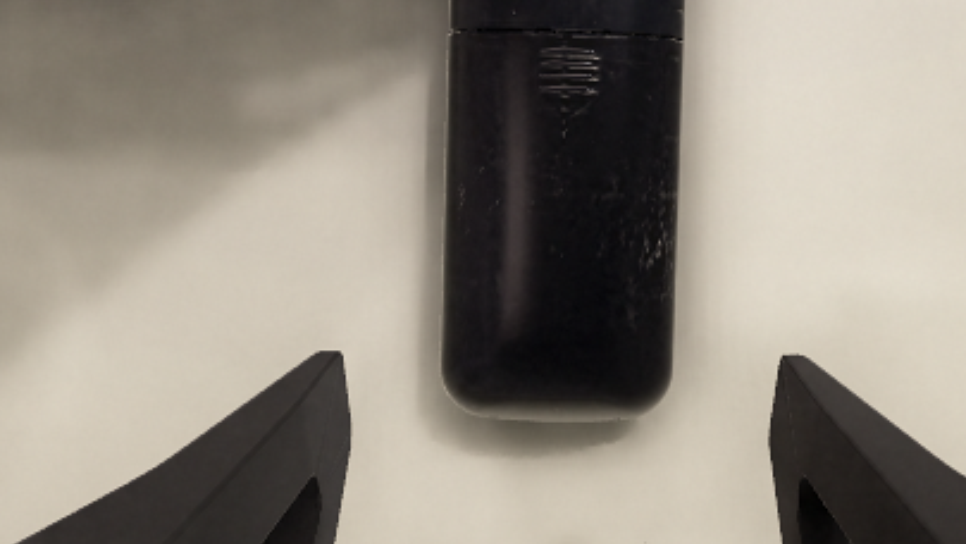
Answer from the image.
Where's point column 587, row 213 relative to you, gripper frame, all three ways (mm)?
4 millimeters right / 6 millimeters up / 32 millimeters forward
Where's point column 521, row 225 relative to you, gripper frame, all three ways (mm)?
7 millimeters left / 5 millimeters up / 31 millimeters forward
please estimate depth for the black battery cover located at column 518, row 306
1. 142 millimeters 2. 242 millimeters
1
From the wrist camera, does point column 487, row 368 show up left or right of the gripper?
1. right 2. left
2
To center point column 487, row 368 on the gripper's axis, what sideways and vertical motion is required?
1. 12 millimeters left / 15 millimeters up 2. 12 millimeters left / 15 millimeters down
2
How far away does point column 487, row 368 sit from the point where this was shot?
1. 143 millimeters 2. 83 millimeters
1
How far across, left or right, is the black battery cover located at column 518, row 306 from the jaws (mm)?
7 millimeters left
